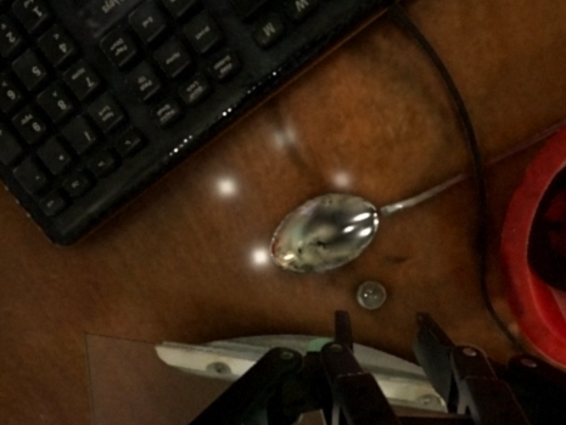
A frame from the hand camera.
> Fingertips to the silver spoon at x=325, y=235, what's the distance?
6.4 cm.
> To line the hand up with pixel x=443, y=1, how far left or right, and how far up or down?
Right by 3.4 cm; up by 16.7 cm.
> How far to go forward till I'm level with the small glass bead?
3.5 cm.
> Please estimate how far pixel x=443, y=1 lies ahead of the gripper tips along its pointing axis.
4.4 cm.
